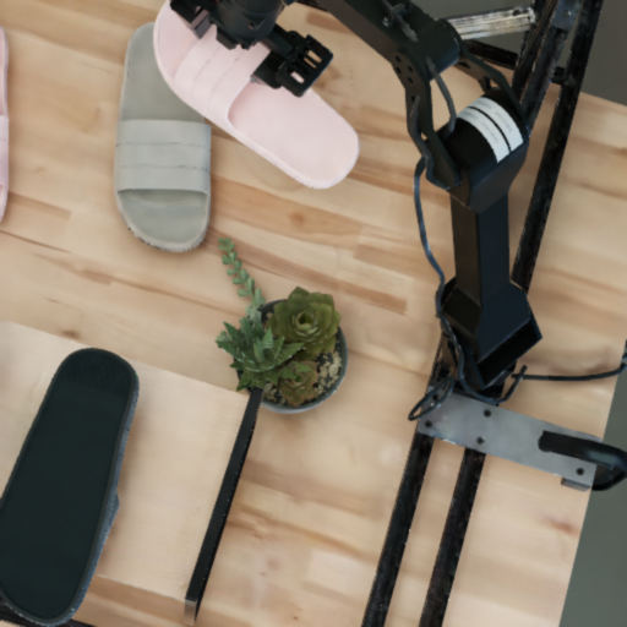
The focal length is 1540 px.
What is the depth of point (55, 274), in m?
1.586
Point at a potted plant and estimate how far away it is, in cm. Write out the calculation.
Location: (300, 371)
Edges: (266, 303), (314, 406)
Size in the image = sqrt((314 - 266)^2 + (406 - 303)^2) = 114 px
Actual size ≈ 11.5 cm
Distance from the camera = focal length * actual size / size in the image = 1540 * 11.5 / 114 = 155.4 cm
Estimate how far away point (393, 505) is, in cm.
155.1
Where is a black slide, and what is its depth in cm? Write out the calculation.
Location: (44, 550)
Edges: (18, 613), (116, 354)
Size in the image = sqrt((116 - 18)^2 + (613 - 354)^2) = 277 px
Actual size ≈ 23.4 cm
Distance from the camera = focal length * actual size / size in the image = 1540 * 23.4 / 277 = 130.1 cm
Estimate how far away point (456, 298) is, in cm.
143.2
